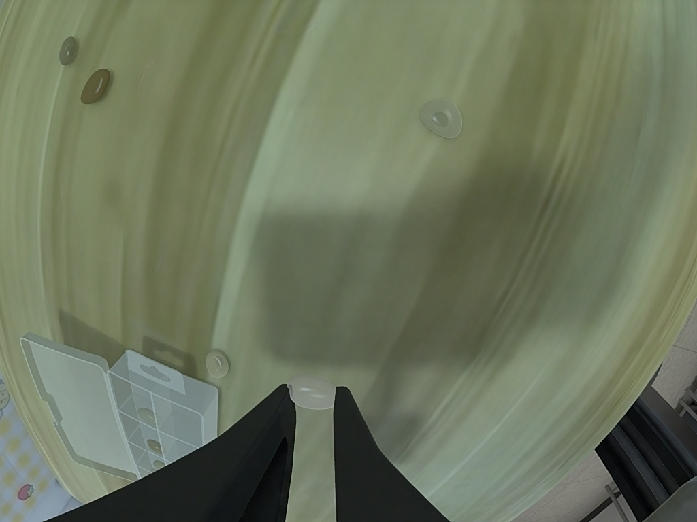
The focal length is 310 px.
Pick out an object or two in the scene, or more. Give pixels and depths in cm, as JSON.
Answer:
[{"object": "small pale pink pebble", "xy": [305, 393], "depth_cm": 7.3}, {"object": "small clear gemstone", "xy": [442, 111], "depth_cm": 9.6}, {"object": "clear plastic compartment box", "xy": [92, 420], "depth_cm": 14.1}, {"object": "brown gemstone", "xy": [97, 81], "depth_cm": 9.0}]

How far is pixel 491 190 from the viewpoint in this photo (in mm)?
110

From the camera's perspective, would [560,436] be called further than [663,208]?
Yes

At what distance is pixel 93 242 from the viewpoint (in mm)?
121

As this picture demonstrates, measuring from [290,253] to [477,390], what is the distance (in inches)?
4.57

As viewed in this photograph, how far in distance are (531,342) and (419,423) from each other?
7.3cm

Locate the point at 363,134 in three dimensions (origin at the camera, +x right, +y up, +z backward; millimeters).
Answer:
(6, 46, -105)

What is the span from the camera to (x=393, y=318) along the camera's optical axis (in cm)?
12.8

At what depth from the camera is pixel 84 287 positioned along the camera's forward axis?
130 millimetres

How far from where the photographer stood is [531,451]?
16.1 centimetres

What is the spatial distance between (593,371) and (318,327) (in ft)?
0.552

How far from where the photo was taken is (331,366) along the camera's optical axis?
0.137m

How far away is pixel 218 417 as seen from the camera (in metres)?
0.153

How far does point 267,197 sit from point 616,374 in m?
0.235

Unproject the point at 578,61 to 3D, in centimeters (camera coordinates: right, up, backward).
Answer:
(10.2, 8.8, -8.8)

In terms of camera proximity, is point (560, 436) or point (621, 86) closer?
point (621, 86)

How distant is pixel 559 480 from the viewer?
0.181m
